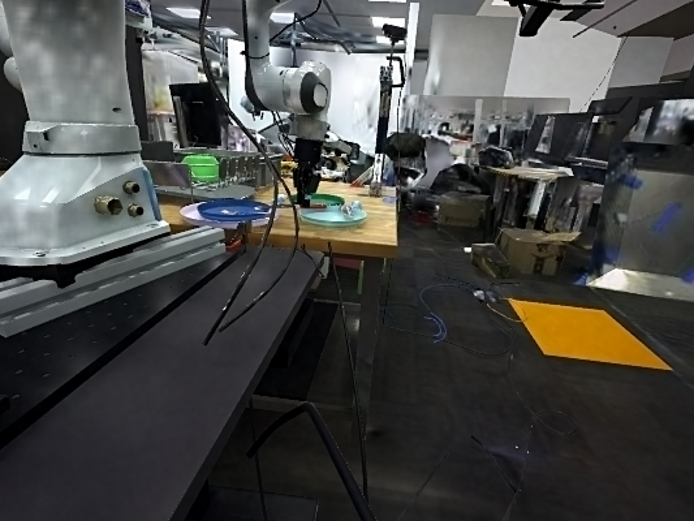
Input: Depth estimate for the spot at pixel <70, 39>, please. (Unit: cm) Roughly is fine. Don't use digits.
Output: Thirty-eight centimetres.
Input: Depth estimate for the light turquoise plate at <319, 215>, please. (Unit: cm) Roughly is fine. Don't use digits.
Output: Ninety-eight centimetres.
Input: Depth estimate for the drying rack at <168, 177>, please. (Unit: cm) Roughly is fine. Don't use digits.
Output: Ninety-six centimetres.
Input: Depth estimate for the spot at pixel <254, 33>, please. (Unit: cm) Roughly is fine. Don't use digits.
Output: Seventy-two centimetres.
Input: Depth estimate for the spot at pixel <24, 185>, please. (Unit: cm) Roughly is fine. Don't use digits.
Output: Thirty-eight centimetres.
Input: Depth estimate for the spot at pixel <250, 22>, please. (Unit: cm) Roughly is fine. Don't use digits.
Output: Seventy-one centimetres.
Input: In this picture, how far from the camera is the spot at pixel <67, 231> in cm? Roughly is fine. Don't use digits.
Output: Thirty-nine centimetres.
